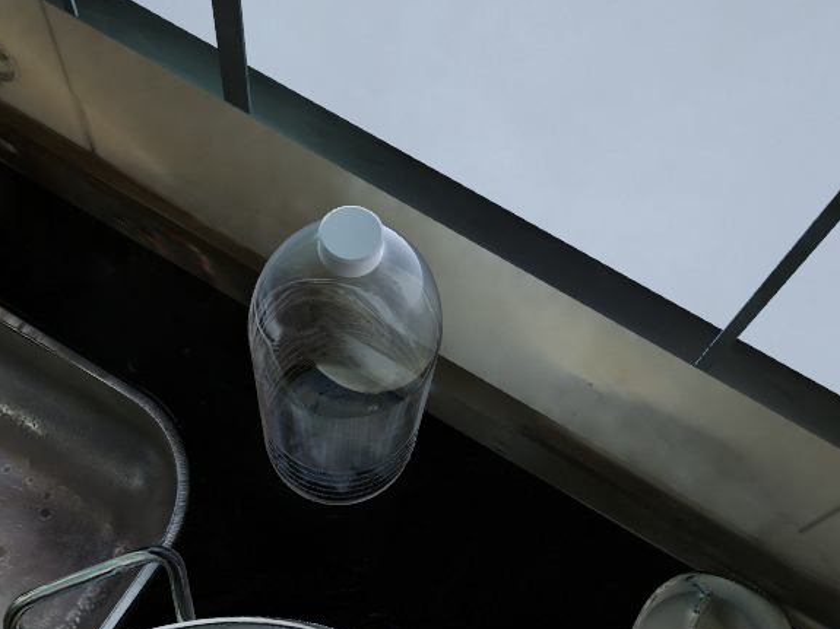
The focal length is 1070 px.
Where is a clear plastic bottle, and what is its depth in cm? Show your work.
Location: (333, 362)
Edge pixels: (252, 362), (436, 362)
Span in the image = 436 - 252 = 184 px
True span: about 9.8 cm
Distance = focal length * true span / span in the image = 1070 * 9.8 / 184 = 57.0 cm
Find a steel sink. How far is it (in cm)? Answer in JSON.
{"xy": [41, 381], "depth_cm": 85.2}
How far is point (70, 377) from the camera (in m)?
0.82
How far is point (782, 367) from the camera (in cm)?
61.0
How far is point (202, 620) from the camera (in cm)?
55.2
